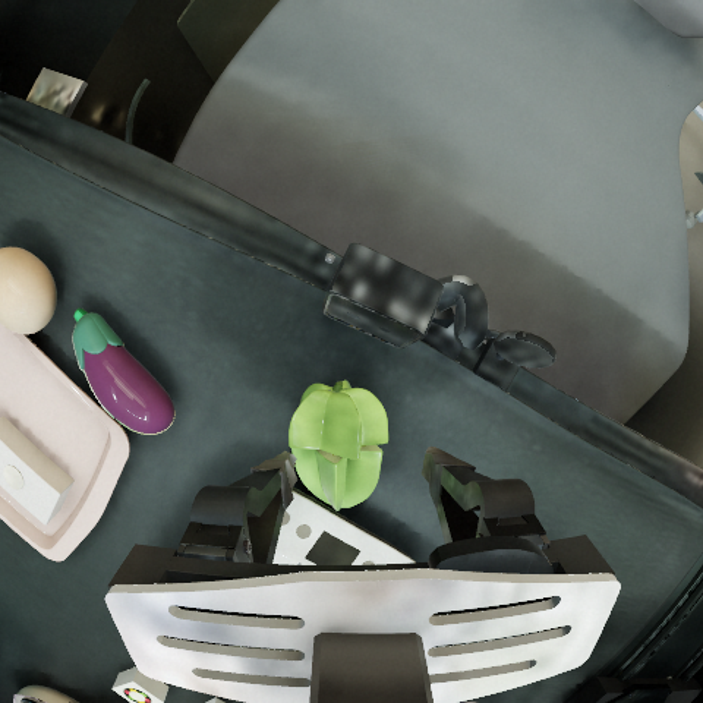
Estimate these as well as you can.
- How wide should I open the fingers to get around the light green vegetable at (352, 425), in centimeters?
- 4.8 centimeters
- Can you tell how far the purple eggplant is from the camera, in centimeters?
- 20.7 centimeters
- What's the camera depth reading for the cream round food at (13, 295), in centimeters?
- 18.4 centimeters
